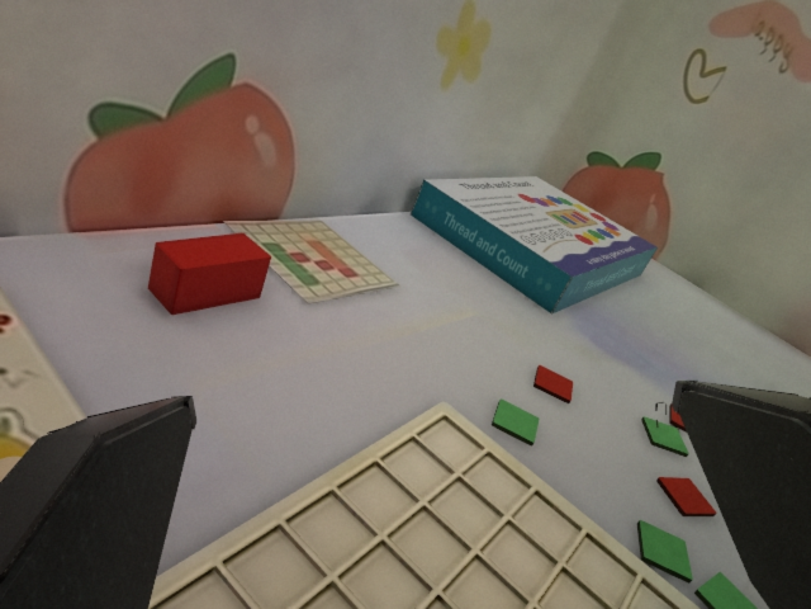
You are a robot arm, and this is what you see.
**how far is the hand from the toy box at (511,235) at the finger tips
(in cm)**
40.9 cm

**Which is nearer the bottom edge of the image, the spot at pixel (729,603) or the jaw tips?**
the spot at pixel (729,603)

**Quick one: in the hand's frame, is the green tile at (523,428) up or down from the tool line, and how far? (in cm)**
14.0 cm down

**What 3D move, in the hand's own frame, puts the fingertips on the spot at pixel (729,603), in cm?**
14.8 cm to the right, 18.1 cm down, 10.8 cm forward

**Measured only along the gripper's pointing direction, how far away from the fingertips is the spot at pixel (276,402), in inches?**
6.3 in

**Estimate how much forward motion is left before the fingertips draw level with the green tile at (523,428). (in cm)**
19.1 cm

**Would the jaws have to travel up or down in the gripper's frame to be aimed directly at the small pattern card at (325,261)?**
down

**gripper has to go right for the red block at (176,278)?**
no

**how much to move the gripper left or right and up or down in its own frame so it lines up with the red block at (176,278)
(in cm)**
11.3 cm to the left, 5.3 cm down

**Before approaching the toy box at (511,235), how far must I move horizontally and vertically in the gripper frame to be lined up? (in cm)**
9.6 cm to the right, 9.0 cm down

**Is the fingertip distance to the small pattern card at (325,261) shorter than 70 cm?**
yes

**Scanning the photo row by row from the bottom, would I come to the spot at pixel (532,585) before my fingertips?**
yes

